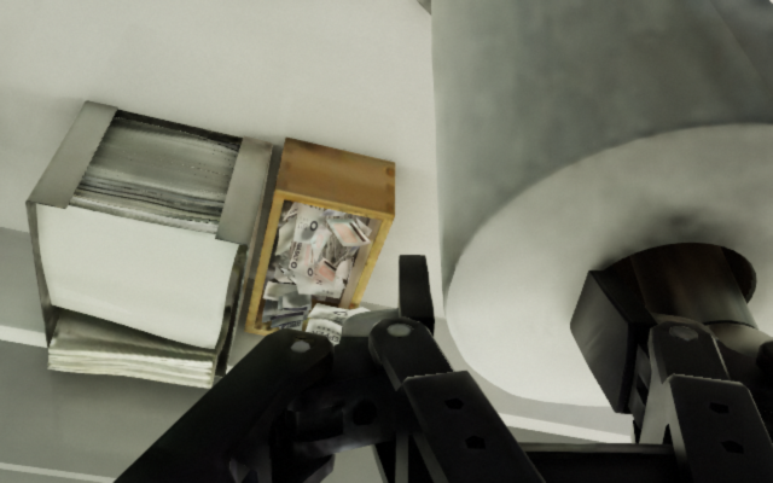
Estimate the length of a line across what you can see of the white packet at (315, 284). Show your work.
Physical span ≈ 4.0 cm
Edges: (295, 281), (342, 289)
Span in the image = √((342 − 295)² + (289 − 281)²) = 48 px
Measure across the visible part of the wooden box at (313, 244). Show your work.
Physical span ≈ 8.9 cm
Edges: (264, 234), (377, 258)
Span in the image = √((377 − 264)² + (258 − 234)²) = 116 px
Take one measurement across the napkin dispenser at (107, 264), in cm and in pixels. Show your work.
Physical span ≈ 12.7 cm
Edges: (39, 250), (226, 290)
Span in the image = √((226 − 39)² + (290 − 250)²) = 191 px
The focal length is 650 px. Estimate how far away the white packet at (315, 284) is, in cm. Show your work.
Depth = focal length × physical span ÷ span in the image = 650 × 4.0 ÷ 48 = 54.2 cm
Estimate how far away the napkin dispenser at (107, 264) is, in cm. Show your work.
Depth = focal length × physical span ÷ span in the image = 650 × 12.7 ÷ 191 = 43.2 cm
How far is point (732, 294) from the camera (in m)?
0.156
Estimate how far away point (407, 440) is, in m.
0.100
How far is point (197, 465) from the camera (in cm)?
8.9
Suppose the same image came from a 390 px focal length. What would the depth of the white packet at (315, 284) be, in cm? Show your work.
Depth = focal length × physical span ÷ span in the image = 390 × 4.0 ÷ 48 = 32.5 cm
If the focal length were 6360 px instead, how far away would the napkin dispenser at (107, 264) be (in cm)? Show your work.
Depth = focal length × physical span ÷ span in the image = 6360 × 12.7 ÷ 191 = 422.9 cm
